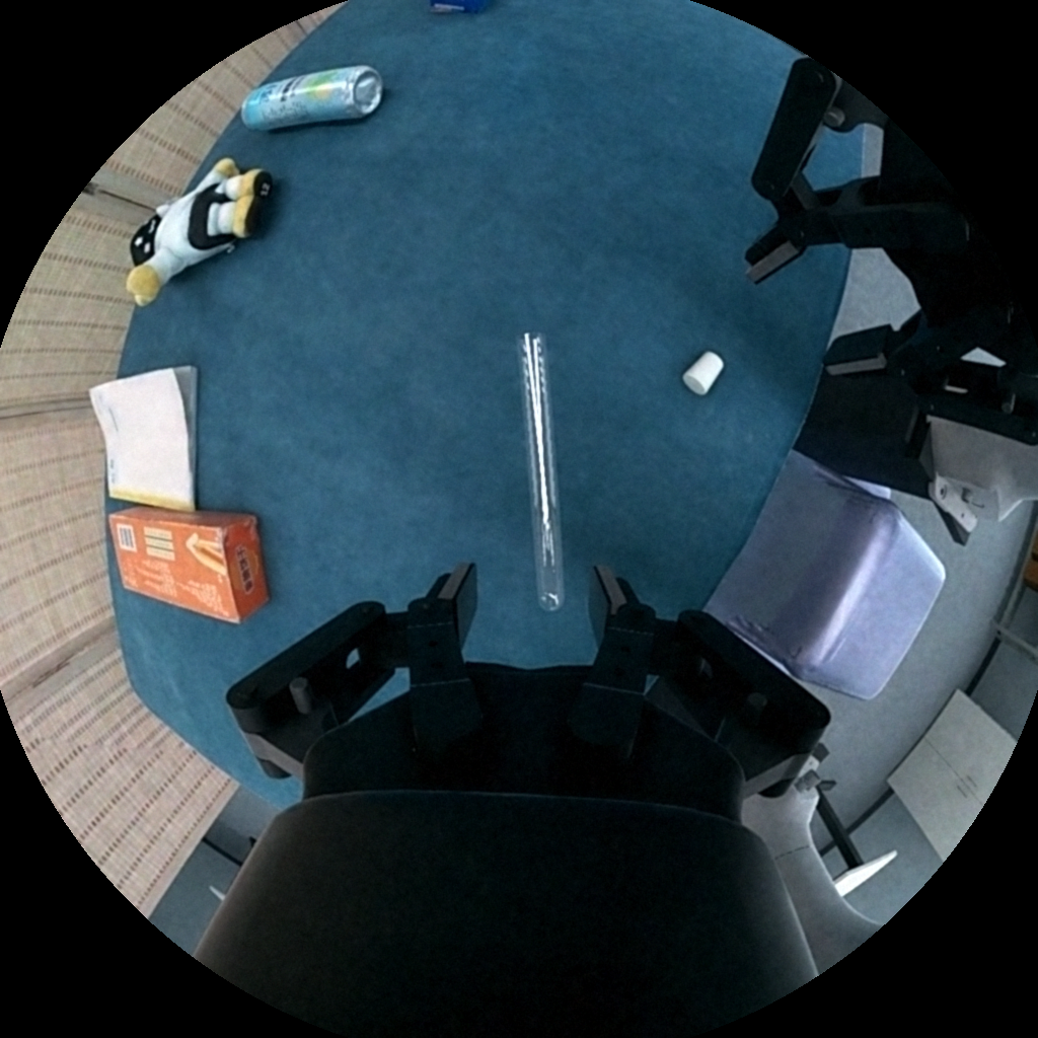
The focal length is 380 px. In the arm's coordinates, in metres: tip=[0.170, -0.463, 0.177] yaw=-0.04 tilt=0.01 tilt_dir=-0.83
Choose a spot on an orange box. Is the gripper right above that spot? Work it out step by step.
Orange box: at (223, 564)
Going straight down, the gripper lands at: (535, 522)
Gap right in the picture ~ -0.253 m
Gap up in the picture ~ -0.034 m
Picture right, in the arm's axes = (cos(yaw), sin(yaw)) = (cos(-0.04), sin(-0.04)) = (0.999, -0.040)
Picture up, in the arm's axes = (-sin(yaw), cos(yaw)) = (0.040, 0.999)
Move = gap right * picture right + gap up * picture up = -0.253 * (0.999, -0.040) + (-0.034) * (0.040, 0.999) = (-0.254, -0.024) m
New position = tip + move = (0.170, -0.463) + (-0.254, -0.024) = (-0.084, -0.487) m
Length of the move = sqrt((-0.254)**2 + (-0.024)**2) = 0.255 m
Lined up (within 0.02 m)? 0.255 >= 0.02, so no
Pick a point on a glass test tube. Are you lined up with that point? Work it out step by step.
Glass test tube: at (545, 486)
Going straight down, the gripper lands at: (535, 522)
Gap right in the picture ~ 0.006 m
Gap up in the picture ~ 0.025 m
Picture right, in the arm's axes = (cos(yaw), sin(yaw)) = (cos(-0.04), sin(-0.04)) = (0.999, -0.040)
Picture up, in the arm's axes = (-sin(yaw), cos(yaw)) = (0.040, 0.999)
Move = gap right * picture right + gap up * picture up = 0.006 * (0.999, -0.040) + 0.025 * (0.040, 0.999) = (0.007, 0.025) m
New position = tip + move = (0.170, -0.463) + (0.007, 0.025) = (0.177, -0.438) m
Length of the move = sqrt(0.007**2 + 0.025**2) = 0.026 m
Lined up (within 0.02 m)? 0.026 >= 0.02, so no
